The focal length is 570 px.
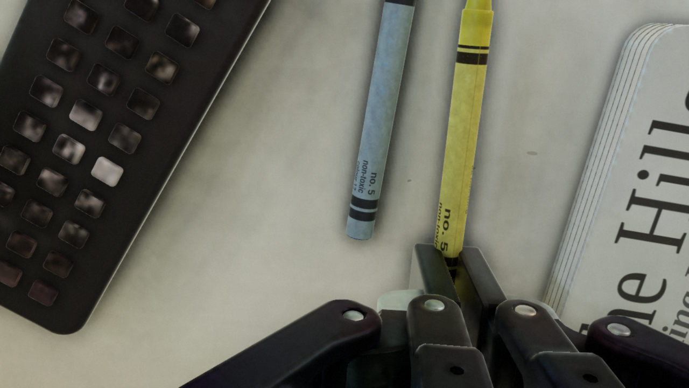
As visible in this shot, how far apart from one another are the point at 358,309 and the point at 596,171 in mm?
83

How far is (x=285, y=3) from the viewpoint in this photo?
0.506ft

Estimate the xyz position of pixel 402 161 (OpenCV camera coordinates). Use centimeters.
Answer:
(1.7, -1.0, 16.8)

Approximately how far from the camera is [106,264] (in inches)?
6.27

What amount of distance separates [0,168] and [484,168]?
13.3cm

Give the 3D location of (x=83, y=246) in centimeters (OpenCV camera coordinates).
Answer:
(-7.2, 1.4, 15.8)

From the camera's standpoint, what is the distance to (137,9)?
0.447ft

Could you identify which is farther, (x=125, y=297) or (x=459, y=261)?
(x=125, y=297)

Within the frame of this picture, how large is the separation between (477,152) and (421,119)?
0.75 inches

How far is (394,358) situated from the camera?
0.12 m

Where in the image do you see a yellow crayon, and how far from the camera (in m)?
(468, 57), 0.145 m

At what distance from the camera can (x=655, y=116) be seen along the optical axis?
14.7cm

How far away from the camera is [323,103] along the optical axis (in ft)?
0.53

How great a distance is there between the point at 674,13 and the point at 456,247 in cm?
8.6

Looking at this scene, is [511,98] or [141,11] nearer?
[141,11]

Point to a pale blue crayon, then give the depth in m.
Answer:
(396, 13), 0.147 m

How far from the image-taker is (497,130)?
165 mm

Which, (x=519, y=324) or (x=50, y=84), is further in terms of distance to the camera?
(x=50, y=84)

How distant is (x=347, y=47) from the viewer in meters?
0.16
